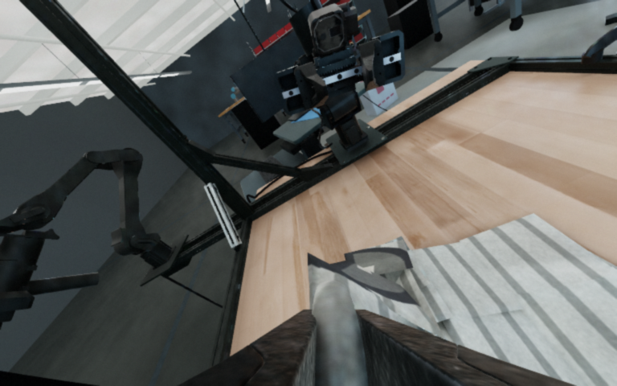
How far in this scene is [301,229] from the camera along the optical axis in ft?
1.54

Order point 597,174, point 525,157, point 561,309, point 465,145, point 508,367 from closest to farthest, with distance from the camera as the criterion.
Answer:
point 508,367, point 561,309, point 597,174, point 525,157, point 465,145

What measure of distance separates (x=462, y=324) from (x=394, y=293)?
0.10 meters

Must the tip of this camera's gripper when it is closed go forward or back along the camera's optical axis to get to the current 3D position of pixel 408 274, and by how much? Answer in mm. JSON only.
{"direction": "forward", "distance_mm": 108}

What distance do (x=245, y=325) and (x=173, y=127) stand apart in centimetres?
42.4

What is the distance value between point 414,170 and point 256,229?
39.9cm

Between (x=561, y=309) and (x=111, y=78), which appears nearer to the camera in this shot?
(x=561, y=309)

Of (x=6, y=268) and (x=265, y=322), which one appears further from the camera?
(x=6, y=268)

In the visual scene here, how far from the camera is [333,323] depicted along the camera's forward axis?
54 millimetres

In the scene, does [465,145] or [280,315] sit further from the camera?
[465,145]

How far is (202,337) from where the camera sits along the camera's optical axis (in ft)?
4.74

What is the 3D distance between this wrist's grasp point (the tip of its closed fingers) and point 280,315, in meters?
0.31

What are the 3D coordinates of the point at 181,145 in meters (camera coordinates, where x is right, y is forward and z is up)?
(-0.287, 0.490, 0.108)

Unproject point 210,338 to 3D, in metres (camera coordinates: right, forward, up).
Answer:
(-0.630, 1.395, -0.941)

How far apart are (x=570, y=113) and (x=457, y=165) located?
16.5 cm

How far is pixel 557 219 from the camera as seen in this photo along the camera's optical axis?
24.0 cm

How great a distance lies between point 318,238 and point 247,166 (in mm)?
253

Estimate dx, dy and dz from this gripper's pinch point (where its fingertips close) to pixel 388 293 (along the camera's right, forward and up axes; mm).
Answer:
(43, 69, -20)

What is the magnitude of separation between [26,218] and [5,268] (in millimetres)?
101

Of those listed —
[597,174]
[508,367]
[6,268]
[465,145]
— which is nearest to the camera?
[508,367]

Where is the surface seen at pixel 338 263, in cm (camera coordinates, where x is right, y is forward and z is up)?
(2.3, 16.5, -5.4)

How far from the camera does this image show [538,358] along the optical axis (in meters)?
0.16

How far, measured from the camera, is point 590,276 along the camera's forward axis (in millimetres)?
182

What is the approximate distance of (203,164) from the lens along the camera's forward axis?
1.689ft

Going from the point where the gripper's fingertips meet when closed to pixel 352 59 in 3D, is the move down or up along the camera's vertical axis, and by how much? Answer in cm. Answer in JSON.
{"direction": "up", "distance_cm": 23.9}

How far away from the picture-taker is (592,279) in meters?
0.18

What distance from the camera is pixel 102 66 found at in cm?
39.9
